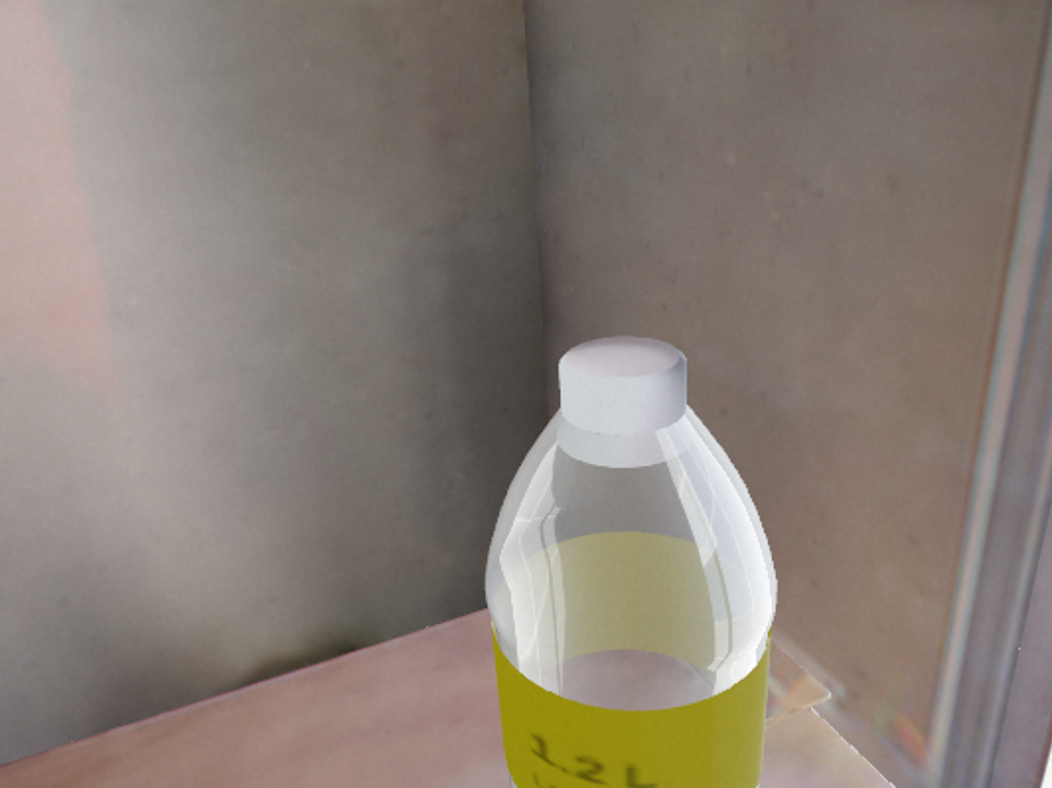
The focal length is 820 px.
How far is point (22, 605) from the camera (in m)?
1.062
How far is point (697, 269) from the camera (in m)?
0.825
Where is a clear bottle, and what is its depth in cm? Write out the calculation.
Position in the image: (670, 555)
Edges: (486, 596), (775, 596)
Size in the image = 775 - 486 = 289 px
Real size: about 7.0 cm
Depth = focal length * real size / size in the image = 820 * 7.0 / 289 = 19.9 cm
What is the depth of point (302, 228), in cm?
103.9
